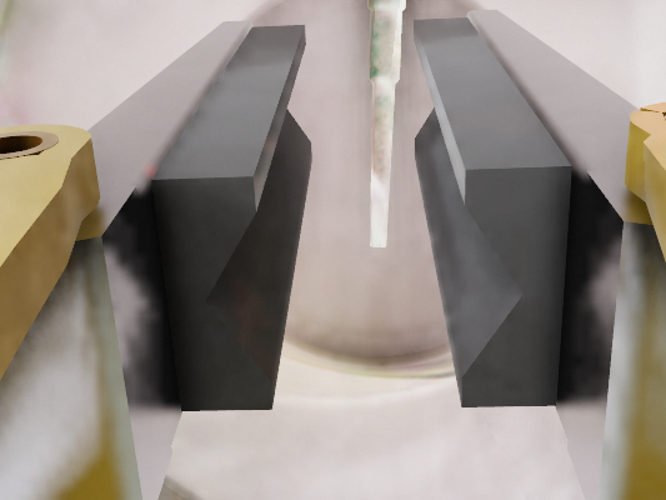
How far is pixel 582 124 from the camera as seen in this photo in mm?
70

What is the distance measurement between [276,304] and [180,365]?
1.4cm

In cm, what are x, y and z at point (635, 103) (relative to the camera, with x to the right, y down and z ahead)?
(4.3, -2.1, 12.9)

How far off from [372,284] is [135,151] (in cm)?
11.7

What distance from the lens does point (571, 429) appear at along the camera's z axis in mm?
66

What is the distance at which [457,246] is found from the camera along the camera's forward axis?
0.088 meters

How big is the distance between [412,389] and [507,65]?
0.079 m

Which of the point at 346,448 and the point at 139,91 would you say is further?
the point at 346,448

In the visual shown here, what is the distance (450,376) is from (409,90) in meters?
0.058

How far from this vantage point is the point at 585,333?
0.201 ft

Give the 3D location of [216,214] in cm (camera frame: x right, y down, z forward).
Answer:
(-0.9, -0.3, 6.6)

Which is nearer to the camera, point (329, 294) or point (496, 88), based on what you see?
point (496, 88)

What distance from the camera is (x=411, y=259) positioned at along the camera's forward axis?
182mm

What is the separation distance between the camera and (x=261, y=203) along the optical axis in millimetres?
95

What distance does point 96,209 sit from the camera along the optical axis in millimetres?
57

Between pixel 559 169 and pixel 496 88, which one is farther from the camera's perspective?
pixel 496 88

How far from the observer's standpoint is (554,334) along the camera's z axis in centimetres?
6.9
